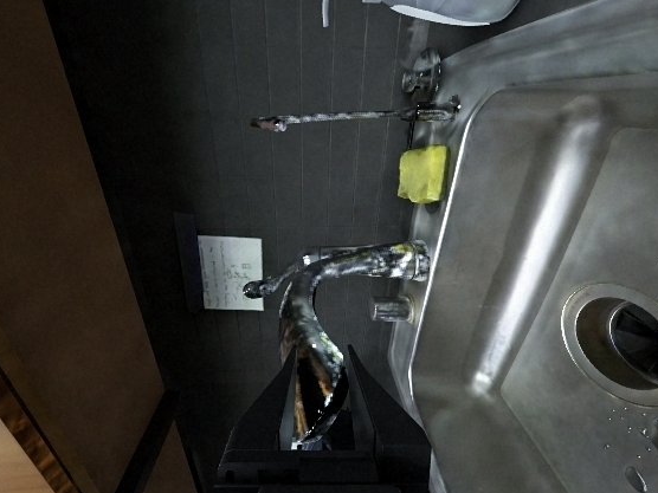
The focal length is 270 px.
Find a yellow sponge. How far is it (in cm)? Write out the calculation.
Pixel: (418, 172)
Endpoints: (422, 203), (426, 146)
Size in the image = sqrt((426 - 422)**2 + (203 - 146)**2) = 57 px
Real size ~ 7.3 cm
Depth = focal length * real size / size in the image = 270 * 7.3 / 57 = 34.6 cm
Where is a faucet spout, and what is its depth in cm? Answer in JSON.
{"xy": [320, 358], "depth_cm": 18.4}
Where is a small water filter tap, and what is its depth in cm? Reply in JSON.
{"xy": [427, 114], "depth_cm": 33.2}
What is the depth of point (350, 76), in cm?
42.7
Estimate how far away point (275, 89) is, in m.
0.431
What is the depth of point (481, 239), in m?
0.370
